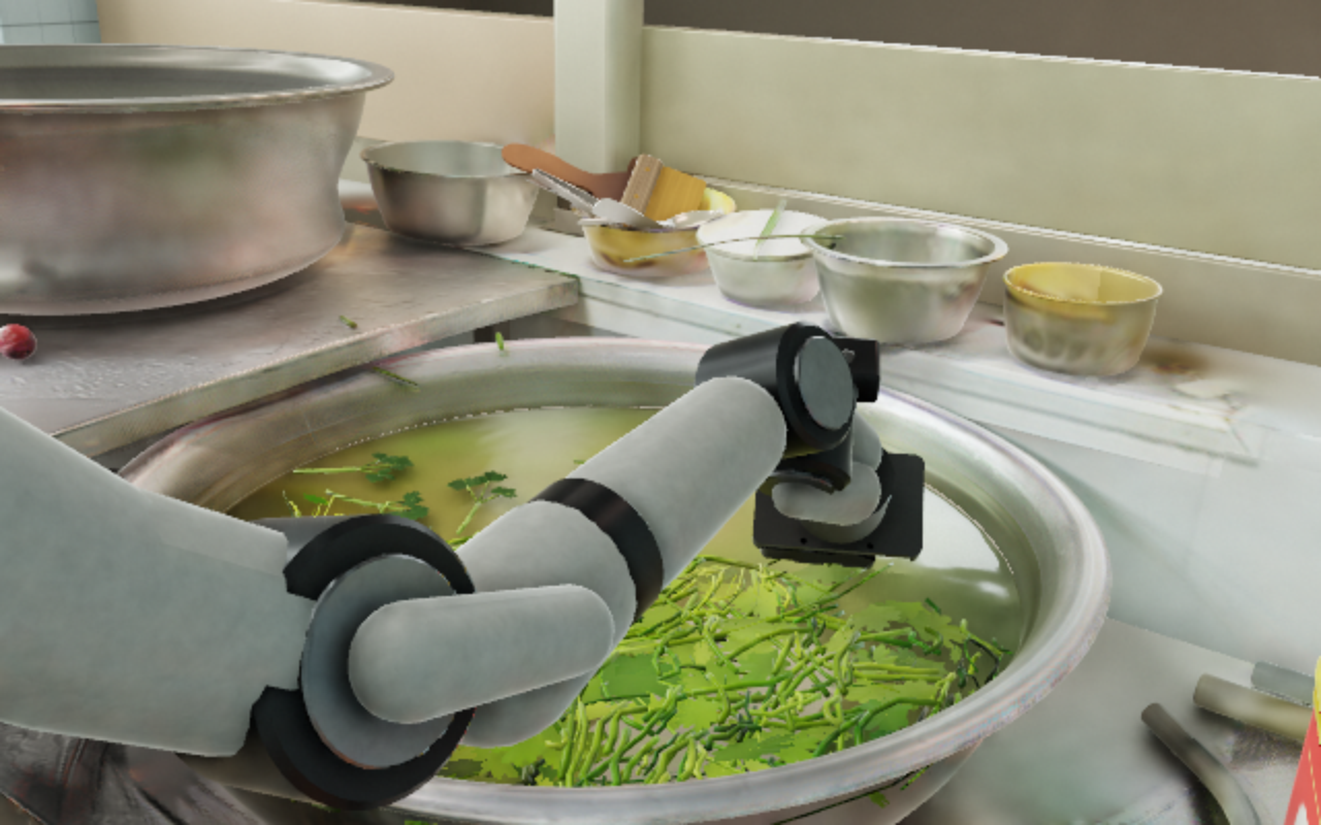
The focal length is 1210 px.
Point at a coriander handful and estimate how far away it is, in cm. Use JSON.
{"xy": [684, 708], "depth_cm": 66.8}
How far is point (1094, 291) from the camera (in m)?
1.063
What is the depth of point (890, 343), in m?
1.058
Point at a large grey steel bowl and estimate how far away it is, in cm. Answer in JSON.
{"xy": [203, 147], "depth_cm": 93.9}
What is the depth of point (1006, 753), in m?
0.828
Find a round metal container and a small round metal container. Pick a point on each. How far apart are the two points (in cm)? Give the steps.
Round metal container: pixel (923, 298), depth ≈ 102.2 cm
Small round metal container: pixel (1086, 308), depth ≈ 95.6 cm
Offset in the image plane ≈ 11.6 cm
Depth offset = 102.2 - 95.6 = 6.6 cm
Total distance = √(offset in the image plane² + depth offset²) = √(11.6² + 6.6²) = 13.3 cm
